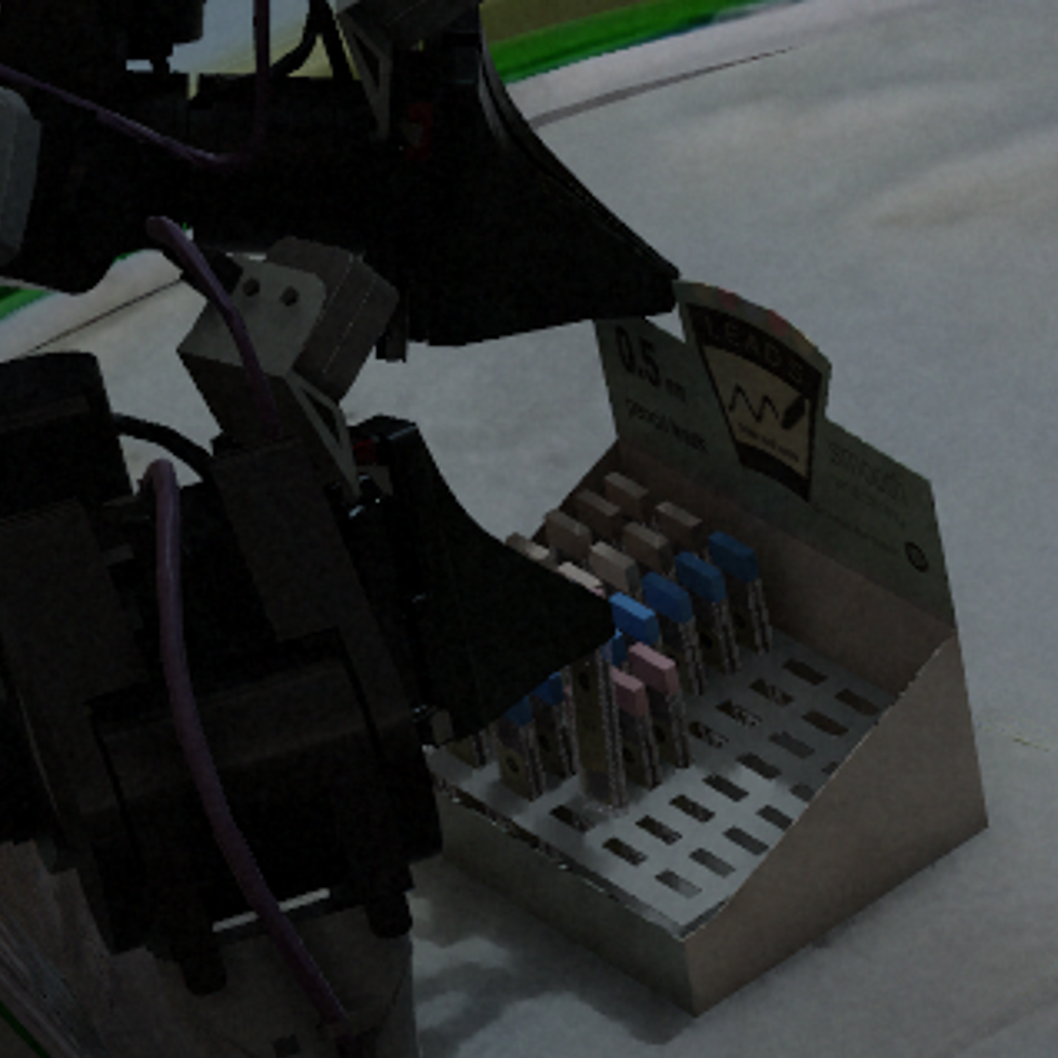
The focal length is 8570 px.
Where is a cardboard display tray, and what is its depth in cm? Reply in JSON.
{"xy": [693, 417], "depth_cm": 275.2}
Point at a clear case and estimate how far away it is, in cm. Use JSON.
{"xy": [607, 766], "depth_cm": 267.7}
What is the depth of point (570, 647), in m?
2.648
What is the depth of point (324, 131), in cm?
268.7
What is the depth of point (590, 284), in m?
2.731
